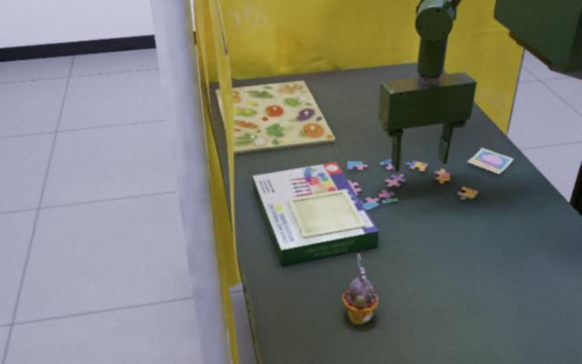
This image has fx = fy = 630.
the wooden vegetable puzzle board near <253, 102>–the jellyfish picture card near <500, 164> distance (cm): 57.5
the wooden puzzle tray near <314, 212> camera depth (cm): 107.4
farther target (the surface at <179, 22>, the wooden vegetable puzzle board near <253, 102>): wooden vegetable puzzle board near <253, 102>
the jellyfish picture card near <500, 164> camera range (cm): 125.4
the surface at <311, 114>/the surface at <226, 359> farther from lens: surface at <311, 114>
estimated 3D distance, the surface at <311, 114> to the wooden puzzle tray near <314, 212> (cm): 40.8
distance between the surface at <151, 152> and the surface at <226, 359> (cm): 226.2
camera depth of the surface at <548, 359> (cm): 85.7
